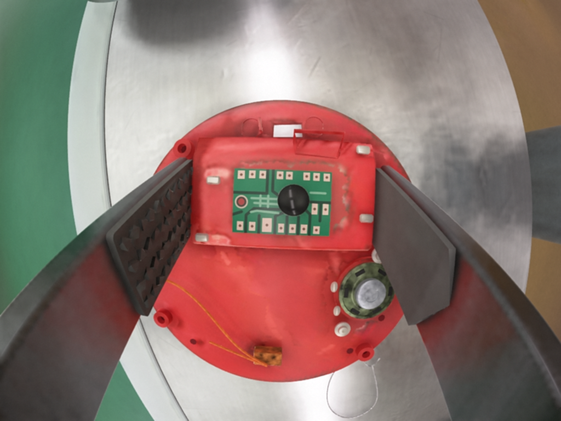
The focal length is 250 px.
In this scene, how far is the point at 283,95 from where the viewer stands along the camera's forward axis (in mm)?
121

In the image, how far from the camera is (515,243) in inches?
4.77

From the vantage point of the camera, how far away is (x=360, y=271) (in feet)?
0.297

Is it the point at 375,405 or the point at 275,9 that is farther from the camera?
the point at 375,405

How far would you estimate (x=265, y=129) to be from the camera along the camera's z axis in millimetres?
93

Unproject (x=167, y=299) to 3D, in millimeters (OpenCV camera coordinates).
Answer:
(-50, 39, 97)

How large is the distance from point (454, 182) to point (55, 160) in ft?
0.926

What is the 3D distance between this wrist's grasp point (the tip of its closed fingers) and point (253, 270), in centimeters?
3.3

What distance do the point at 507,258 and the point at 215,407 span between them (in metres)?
0.244

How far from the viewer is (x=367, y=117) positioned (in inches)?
4.73

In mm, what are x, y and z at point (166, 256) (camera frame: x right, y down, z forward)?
(-32, 13, 64)

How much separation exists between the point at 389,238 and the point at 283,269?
0.044 meters

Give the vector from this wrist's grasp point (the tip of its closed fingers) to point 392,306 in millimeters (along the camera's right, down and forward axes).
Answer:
(49, 49, 7)

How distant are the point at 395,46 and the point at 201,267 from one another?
0.160 metres

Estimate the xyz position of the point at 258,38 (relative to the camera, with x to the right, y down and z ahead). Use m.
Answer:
(-0.013, -0.099, 0.118)

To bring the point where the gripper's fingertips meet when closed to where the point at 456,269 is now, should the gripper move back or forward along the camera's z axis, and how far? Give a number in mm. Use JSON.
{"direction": "back", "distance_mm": 49}

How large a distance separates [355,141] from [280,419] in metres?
0.196

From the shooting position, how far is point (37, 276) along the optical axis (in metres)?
0.026

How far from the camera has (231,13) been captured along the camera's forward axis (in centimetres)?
11.7

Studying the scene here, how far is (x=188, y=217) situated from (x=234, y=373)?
0.077 m

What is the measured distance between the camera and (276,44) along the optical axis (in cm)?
11.8

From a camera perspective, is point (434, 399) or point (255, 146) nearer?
point (255, 146)

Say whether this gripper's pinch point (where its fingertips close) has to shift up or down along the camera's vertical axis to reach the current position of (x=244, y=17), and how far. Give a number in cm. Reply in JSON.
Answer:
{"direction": "up", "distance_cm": 11.1}

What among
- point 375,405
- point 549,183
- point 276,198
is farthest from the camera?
point 549,183

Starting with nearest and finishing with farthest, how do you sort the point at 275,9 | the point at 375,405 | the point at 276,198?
1. the point at 276,198
2. the point at 275,9
3. the point at 375,405

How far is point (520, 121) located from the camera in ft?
0.370
